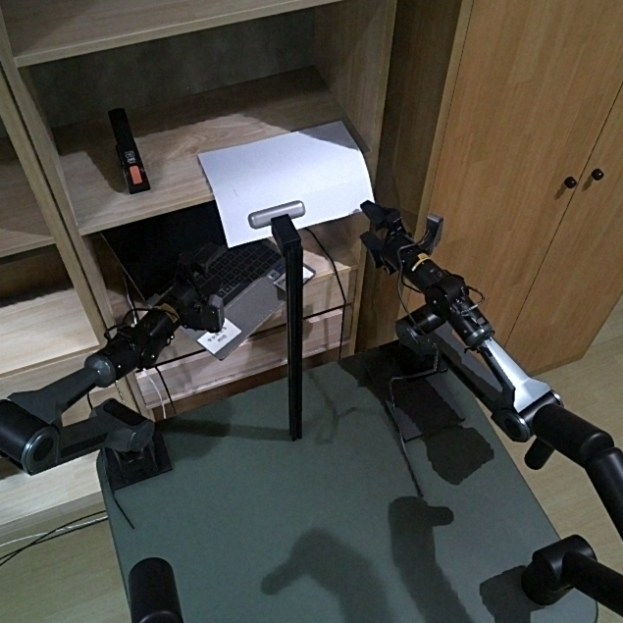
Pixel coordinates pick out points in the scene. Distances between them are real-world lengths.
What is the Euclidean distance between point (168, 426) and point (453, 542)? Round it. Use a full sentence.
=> The 3D distance between point (168, 426) and point (453, 542) comes to 0.6 m.
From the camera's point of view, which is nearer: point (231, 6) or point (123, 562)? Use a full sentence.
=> In the depth comparison of point (231, 6) and point (123, 562), the closer one is point (231, 6).
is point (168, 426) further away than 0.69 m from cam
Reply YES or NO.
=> YES
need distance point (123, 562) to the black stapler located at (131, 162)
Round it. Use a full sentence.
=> Point (123, 562) and the black stapler located at (131, 162) sit about 0.7 m from each other.
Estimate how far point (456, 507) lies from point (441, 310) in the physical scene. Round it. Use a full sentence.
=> The segment joining point (441, 310) and point (456, 507) has a length of 0.4 m.
